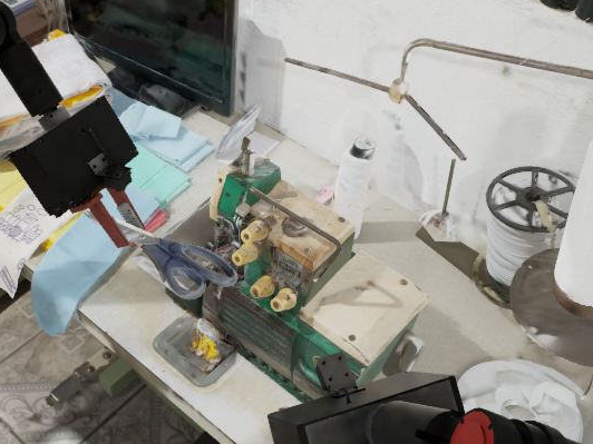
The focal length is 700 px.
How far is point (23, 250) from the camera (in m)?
1.101
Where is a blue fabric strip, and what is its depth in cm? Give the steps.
Location: (76, 276)
Endpoints: (44, 255), (90, 289)
Size in the image = √((90 − 44)² + (289 − 255)²) = 57 px
Actual size ≈ 9.1 cm
Distance = focal length × actual size / size in the image = 700 × 9.1 / 57 = 111.8 cm
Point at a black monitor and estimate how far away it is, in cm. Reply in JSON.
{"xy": [192, 50], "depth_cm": 126.4}
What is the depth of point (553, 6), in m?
0.875
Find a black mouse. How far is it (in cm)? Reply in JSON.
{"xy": [172, 99], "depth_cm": 134.3}
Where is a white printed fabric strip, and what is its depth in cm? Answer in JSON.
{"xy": [20, 237], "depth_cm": 111.2}
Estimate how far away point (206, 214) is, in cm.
102.8
